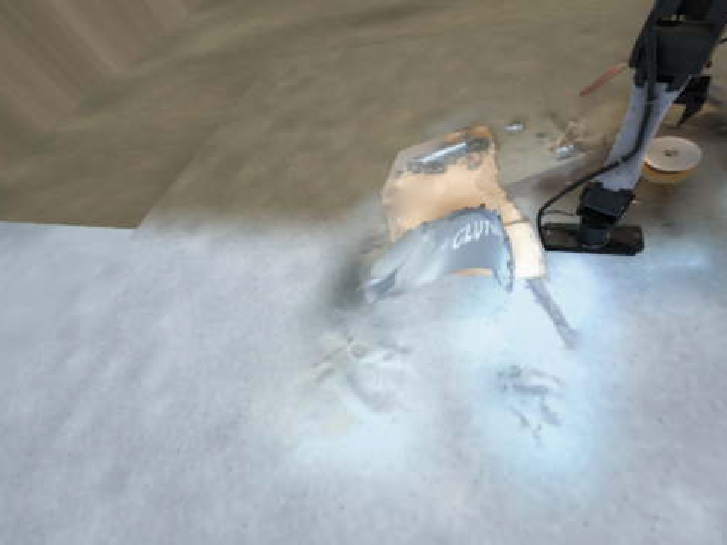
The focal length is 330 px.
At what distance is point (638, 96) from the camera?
0.463 metres

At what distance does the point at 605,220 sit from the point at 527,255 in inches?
6.75

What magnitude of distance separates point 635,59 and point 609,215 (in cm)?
29.3

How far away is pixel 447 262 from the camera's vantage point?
2.285ft

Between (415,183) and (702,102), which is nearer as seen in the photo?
(702,102)

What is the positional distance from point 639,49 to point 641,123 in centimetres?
10.5

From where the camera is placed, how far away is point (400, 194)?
3.252 feet

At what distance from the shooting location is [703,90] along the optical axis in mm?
589

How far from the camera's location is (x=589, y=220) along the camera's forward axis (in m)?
0.643

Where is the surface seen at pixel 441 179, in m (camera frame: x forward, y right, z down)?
(0.972, 0.256, -0.283)

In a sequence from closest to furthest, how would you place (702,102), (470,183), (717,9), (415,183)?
(717,9), (702,102), (470,183), (415,183)

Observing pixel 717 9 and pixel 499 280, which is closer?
pixel 717 9

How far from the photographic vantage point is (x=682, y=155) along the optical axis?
0.704 meters

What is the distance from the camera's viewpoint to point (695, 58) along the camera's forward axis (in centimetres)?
38.9

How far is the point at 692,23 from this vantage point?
389mm

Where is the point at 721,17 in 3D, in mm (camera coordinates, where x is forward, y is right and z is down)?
(365, 459, -323)

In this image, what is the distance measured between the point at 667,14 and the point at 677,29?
0.026m
